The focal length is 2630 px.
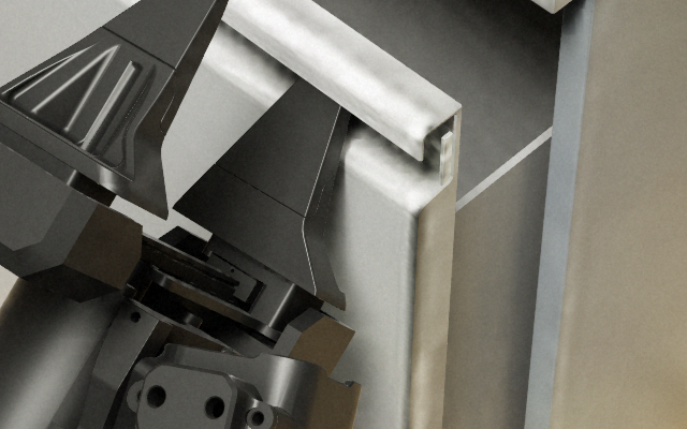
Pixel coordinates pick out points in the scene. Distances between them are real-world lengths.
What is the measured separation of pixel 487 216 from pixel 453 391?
0.293ft

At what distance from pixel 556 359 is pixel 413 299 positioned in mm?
132

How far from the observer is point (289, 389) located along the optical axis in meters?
0.72

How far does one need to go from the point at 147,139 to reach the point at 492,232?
225 mm

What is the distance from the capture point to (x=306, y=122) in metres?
0.82

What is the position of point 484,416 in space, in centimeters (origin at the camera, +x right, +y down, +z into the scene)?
(5.4, 7.7, 100.0)

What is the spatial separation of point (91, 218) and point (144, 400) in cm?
6.0

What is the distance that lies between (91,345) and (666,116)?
259 millimetres

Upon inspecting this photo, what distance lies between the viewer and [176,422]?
0.71m

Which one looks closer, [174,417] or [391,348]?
[174,417]

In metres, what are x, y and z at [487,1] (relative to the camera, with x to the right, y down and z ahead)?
(0.067, -0.099, 1.225)

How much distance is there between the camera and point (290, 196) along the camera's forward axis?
815mm

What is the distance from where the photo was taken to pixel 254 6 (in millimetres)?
820

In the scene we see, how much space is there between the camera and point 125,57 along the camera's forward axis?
726mm

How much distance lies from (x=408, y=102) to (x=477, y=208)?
4.28 inches

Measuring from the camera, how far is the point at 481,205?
896 millimetres

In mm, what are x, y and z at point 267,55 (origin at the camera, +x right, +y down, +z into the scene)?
(-25, -52, 852)

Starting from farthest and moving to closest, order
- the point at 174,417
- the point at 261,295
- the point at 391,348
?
1. the point at 391,348
2. the point at 261,295
3. the point at 174,417

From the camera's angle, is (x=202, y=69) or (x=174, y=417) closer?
(x=174, y=417)

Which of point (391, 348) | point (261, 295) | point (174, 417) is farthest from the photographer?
point (391, 348)

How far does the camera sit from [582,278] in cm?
93.8

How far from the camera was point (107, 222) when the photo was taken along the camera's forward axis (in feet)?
2.27
